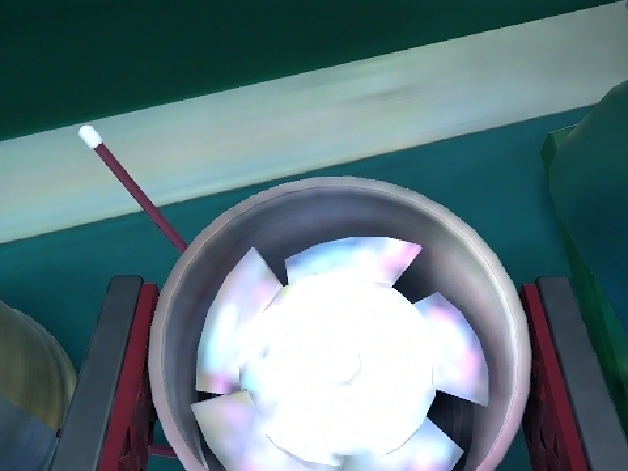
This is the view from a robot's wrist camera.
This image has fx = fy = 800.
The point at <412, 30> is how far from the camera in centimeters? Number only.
26.9

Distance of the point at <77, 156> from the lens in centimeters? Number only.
24.7

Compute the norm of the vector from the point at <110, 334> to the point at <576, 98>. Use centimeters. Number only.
18.3

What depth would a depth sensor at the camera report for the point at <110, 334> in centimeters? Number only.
12.1

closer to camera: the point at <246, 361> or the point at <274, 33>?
point at <246, 361>

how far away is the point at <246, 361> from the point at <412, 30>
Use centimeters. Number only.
17.2

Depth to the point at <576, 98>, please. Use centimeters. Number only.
25.3

